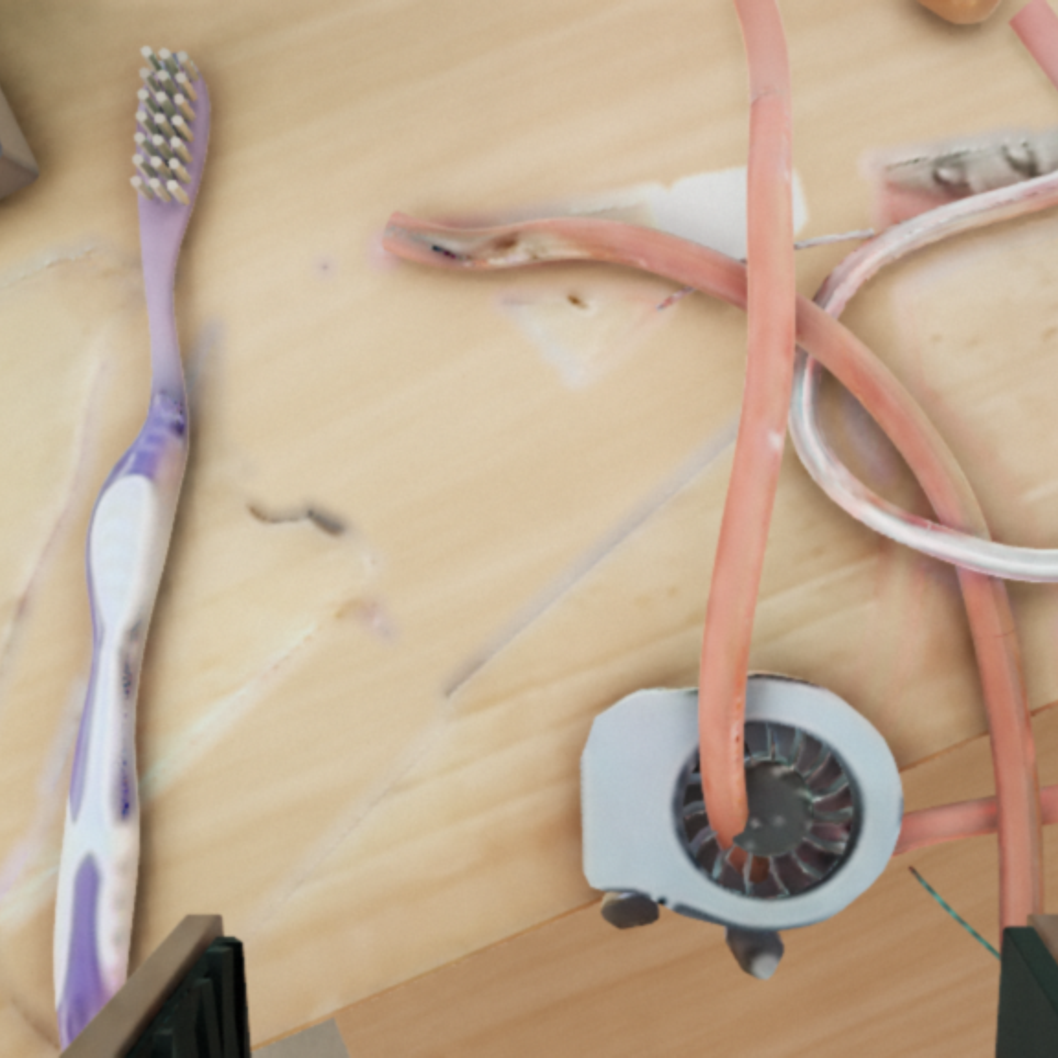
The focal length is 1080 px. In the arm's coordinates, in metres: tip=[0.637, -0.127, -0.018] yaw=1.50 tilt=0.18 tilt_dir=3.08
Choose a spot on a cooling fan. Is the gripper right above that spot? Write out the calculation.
Cooling fan: at (798, 765)
Going straight down, the gripper lands at: (633, 818)
Error right in the picture ≈ 0.032 m
Error up in the picture ≈ 0.007 m
Picture right, in the arm's axes = (cos(yaw), sin(yaw)) = (cos(1.50), sin(1.50)) = (0.071, 0.997)
Picture up, in the arm's axes = (-sin(yaw), cos(yaw)) = (-0.997, 0.071)
Move = error right × picture right + error up × picture up = 0.032 × (0.071, 0.997) + 0.007 × (-0.997, 0.071) = (-0.005, 0.032) m
Goal = tip + move = (0.637, -0.127) + (-0.005, 0.032) = (0.632, -0.095) m
Length of the move = √((-0.005)² + 0.032²) = 0.032 m
Lined up (within 0.02 m)? 0.032 ≥ 0.02, so no
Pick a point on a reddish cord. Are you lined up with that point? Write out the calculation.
Reddish cord: at (1012, 755)
Going straight down, the gripper lands at: (633, 818)
Error right in the picture ≈ 0.070 m
Error up in the picture ≈ 0.010 m
Picture right, in the arm's axes = (cos(yaw), sin(yaw)) = (cos(1.50), sin(1.50)) = (0.071, 0.997)
Picture up, in the arm's axes = (-sin(yaw), cos(yaw)) = (-0.997, 0.071)
Move = error right × picture right + error up × picture up = 0.070 × (0.071, 0.997) + 0.010 × (-0.997, 0.071) = (-0.005, 0.071) m
Goal = tip + move = (0.637, -0.127) + (-0.005, 0.071) = (0.632, -0.056) m
Length of the move = √((-0.005)² + 0.071²) = 0.071 m
Lined up (within 0.02 m)? 0.071 ≥ 0.02, so no
